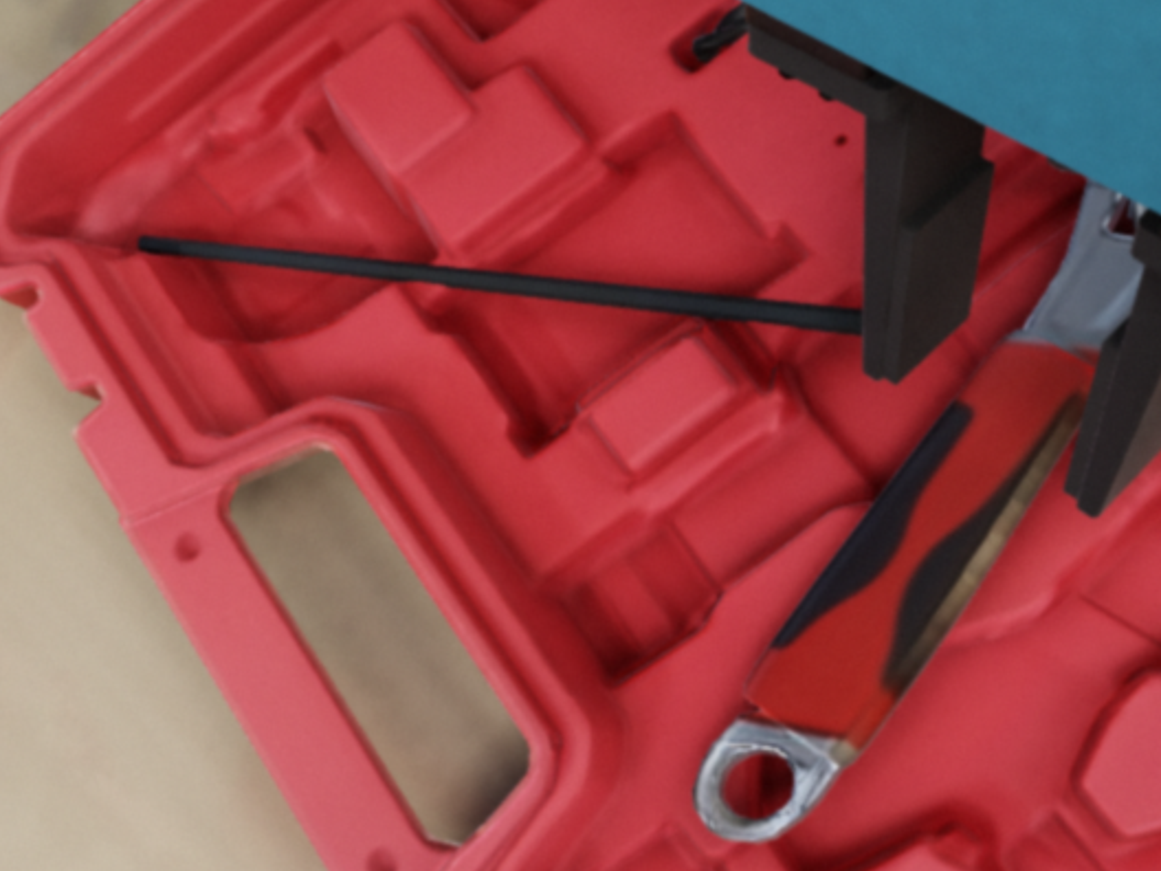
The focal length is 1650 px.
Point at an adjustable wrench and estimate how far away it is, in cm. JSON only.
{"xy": [821, 700], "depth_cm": 30.8}
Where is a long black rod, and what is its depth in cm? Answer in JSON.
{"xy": [493, 280], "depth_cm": 36.4}
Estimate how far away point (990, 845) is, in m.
0.315
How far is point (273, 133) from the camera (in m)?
0.400
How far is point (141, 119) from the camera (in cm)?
39.8
